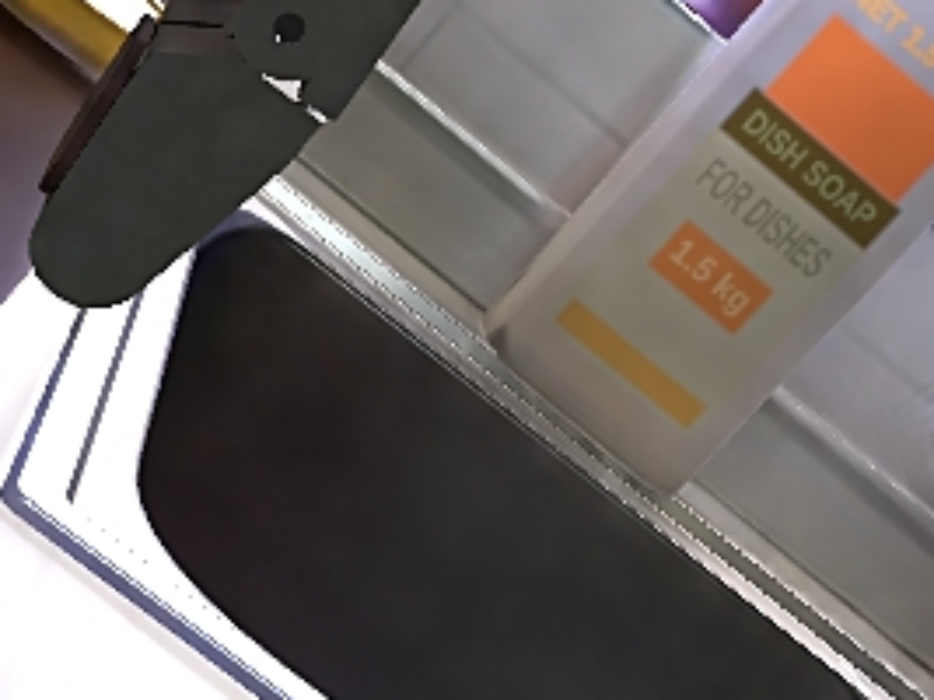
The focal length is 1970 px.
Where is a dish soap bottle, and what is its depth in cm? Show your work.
Position in the image: (694, 229)
Opposite edges: (668, 107), (870, 289)
Apparent size = sqrt((870 - 668)^2 + (289 - 107)^2) = 272 px
Physical size: about 11.3 cm
Depth = focal length * physical size / apparent size = 1970 * 11.3 / 272 = 81.8 cm
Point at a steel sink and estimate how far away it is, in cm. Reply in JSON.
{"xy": [463, 575], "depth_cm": 81.6}
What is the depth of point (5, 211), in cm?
44.3
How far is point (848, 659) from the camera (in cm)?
86.0
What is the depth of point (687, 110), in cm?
82.3
